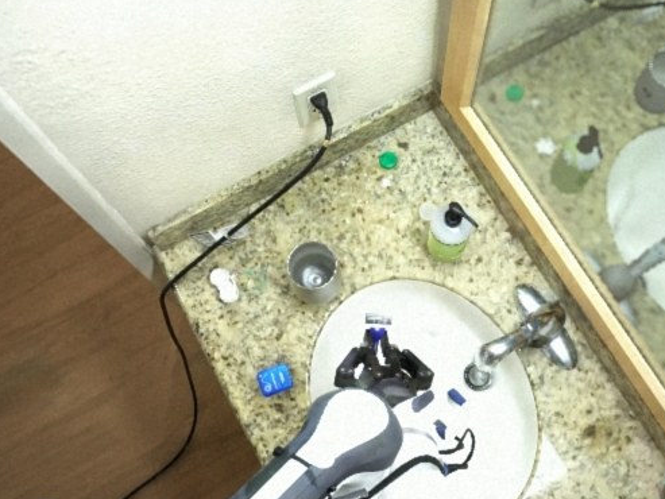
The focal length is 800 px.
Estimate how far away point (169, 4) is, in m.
0.876
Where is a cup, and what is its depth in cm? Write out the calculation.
Position in the image: (313, 286)
Edge pixels: (314, 241), (314, 304)
Span in the image = 304 - 241 = 63 px
Real span: about 10.2 cm
Depth = focal length * real span / span in the image = 800 * 10.2 / 63 = 129.5 cm
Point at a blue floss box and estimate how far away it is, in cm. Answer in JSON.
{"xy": [281, 382], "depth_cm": 127.7}
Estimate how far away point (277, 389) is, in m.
1.274
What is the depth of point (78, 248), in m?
2.245
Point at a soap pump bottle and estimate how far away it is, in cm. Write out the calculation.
Position in the image: (443, 243)
Edge pixels: (430, 228), (469, 239)
Span in the image = sqrt((469 - 430)^2 + (239 - 228)^2) = 41 px
Real span: about 6.4 cm
Depth = focal length * real span / span in the image = 800 * 6.4 / 41 = 124.9 cm
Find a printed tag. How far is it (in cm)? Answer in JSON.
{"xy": [223, 235], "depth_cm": 131.4}
